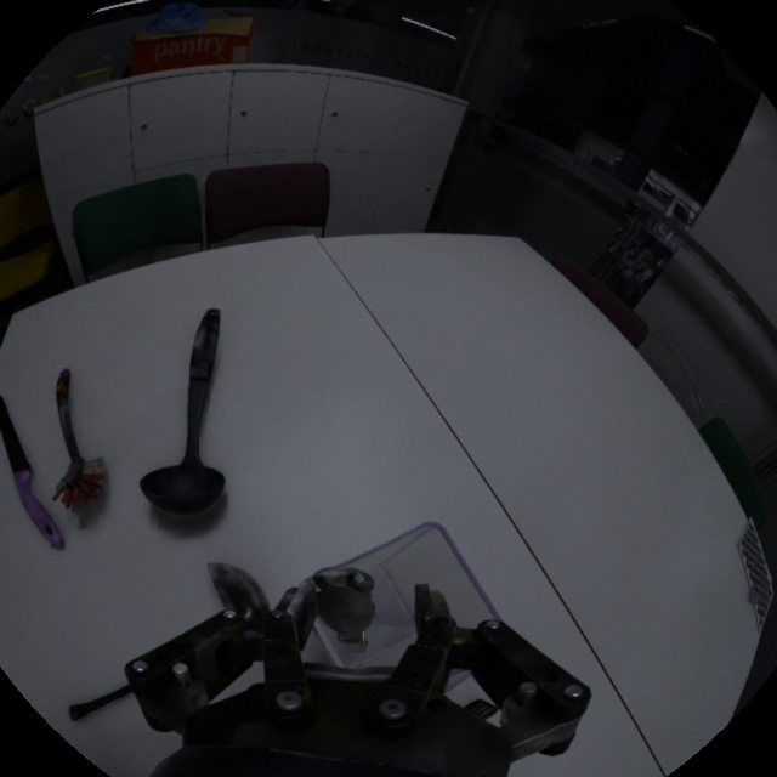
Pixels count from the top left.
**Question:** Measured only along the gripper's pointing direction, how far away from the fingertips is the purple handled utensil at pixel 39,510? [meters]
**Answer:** 0.068 meters

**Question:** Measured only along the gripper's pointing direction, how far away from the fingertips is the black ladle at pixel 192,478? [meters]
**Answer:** 0.173 meters

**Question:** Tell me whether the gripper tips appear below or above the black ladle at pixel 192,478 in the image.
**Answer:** below

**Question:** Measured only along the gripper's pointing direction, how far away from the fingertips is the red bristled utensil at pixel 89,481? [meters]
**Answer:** 0.094 meters

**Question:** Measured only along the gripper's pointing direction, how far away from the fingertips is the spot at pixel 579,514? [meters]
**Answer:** 0.275 meters

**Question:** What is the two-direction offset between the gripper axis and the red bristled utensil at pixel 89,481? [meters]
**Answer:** 0.317 meters to the left / 0.021 meters up

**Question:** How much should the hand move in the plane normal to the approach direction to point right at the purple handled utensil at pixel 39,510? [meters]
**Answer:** 0.405 meters to the left / 0.027 meters down

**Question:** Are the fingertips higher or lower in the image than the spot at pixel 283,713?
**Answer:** higher

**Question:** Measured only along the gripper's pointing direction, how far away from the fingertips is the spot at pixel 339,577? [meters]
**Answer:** 0.023 meters

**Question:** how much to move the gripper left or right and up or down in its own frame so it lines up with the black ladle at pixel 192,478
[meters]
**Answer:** 0.215 meters to the left / 0.030 meters up

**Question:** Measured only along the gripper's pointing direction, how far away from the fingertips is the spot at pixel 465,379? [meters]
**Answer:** 0.355 meters

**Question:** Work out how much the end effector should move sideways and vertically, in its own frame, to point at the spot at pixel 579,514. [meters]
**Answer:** 0.301 meters to the right / 0.042 meters down

